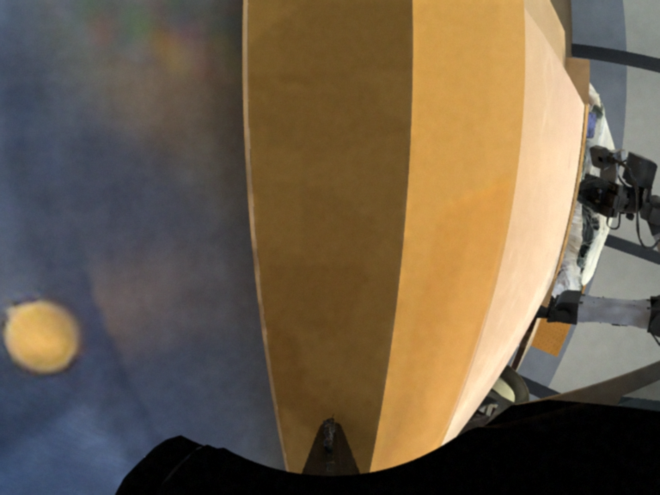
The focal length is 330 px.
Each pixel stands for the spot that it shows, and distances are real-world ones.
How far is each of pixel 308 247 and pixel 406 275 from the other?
1.08 inches

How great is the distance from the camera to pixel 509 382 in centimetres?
143.6

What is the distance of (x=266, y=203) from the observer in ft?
0.30

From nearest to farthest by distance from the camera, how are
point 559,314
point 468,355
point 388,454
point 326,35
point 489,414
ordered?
point 326,35 < point 388,454 < point 468,355 < point 559,314 < point 489,414

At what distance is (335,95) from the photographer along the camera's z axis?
0.07 metres

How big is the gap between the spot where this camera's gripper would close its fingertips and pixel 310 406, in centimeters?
1.2

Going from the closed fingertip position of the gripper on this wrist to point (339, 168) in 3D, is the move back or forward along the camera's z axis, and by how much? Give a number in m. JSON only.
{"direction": "back", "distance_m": 0.034}

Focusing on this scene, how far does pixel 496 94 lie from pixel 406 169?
2.08 inches

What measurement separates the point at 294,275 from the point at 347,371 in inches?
1.25

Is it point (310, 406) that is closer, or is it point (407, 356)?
point (407, 356)

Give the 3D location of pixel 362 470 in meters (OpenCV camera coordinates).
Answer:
(0.012, 0.084, 0.105)

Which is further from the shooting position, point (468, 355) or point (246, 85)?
point (468, 355)

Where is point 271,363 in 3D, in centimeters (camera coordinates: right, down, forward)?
(-2.2, 4.5, 12.0)

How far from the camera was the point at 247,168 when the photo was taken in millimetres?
93

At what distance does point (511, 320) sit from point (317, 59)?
0.808ft

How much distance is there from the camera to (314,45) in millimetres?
64

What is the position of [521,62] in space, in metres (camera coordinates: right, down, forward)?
(0.072, -0.070, 0.097)

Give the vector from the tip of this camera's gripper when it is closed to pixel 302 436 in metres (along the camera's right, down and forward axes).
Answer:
(-0.012, 0.017, 0.021)

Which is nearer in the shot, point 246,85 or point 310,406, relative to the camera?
point 246,85

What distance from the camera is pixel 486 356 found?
198mm

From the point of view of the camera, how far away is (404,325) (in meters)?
0.08

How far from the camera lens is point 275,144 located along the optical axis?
0.269 ft

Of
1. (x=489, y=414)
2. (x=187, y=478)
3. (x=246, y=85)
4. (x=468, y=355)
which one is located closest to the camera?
(x=187, y=478)

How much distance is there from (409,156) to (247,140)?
50mm

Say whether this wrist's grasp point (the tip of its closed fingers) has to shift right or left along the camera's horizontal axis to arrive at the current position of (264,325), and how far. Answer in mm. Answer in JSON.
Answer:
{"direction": "left", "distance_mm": 24}

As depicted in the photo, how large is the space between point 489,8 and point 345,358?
0.11 metres

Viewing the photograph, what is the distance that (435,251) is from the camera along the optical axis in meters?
0.08
